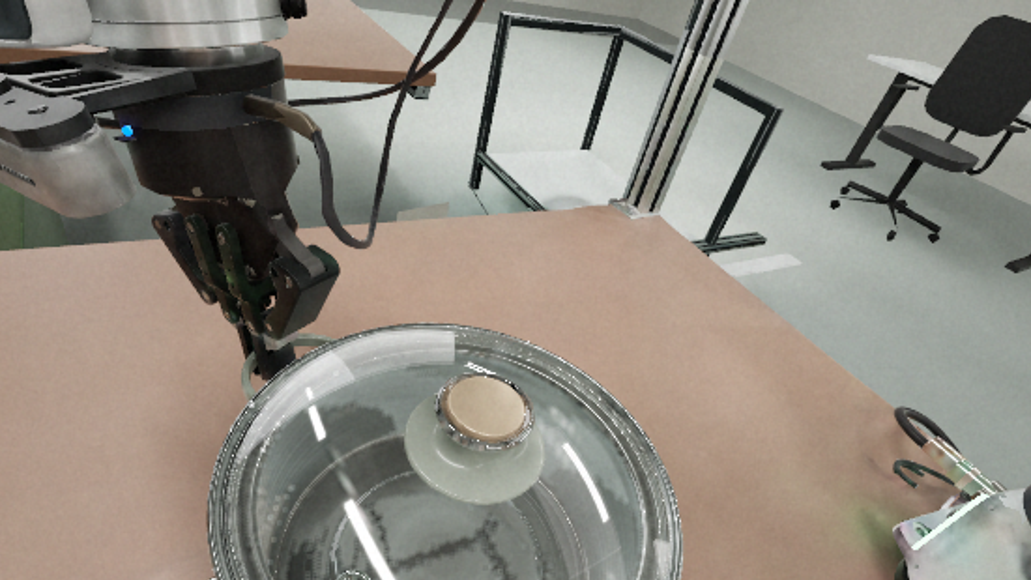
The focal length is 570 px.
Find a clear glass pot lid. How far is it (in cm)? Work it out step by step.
Position in the image: (405, 481)
Opposite edges: (225, 500), (667, 500)
Span in the image = 667 - 225 = 442 px
Actual span ≈ 21.6 cm
Distance from the camera = focal length · actual span / span in the image = 570 · 21.6 / 442 = 27.9 cm
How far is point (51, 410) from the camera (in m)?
0.434
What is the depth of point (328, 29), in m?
1.372
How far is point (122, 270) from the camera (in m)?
0.569
